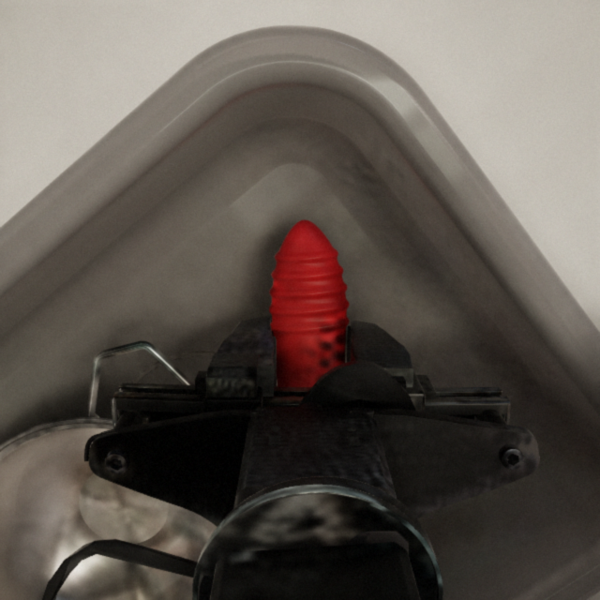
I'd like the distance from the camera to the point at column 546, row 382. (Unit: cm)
Depth: 20.5 cm.
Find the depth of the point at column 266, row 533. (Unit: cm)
It's 9.8 cm away.
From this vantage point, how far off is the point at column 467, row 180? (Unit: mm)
I'd say 152 mm.
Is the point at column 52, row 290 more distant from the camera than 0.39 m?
nope
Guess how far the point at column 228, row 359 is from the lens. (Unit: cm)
Looks like 16.4 cm.
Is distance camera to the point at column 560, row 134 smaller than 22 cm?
yep
